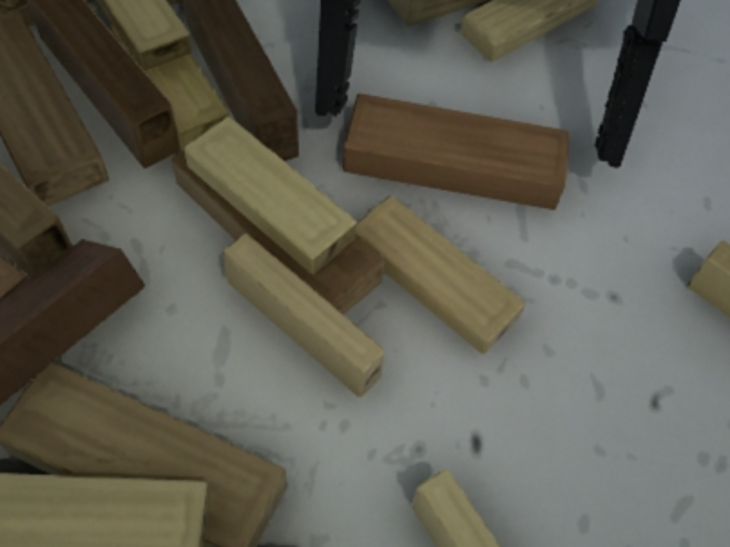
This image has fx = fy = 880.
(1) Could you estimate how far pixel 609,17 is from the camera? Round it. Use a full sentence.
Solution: Along the camera's viewing axis, pixel 609,17 is 31 cm out.
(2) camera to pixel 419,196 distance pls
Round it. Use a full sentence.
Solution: The image puts pixel 419,196 at a depth of 27 cm.
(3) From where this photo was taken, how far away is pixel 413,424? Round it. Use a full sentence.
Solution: From the viewpoint of this photo, pixel 413,424 is 23 cm away.
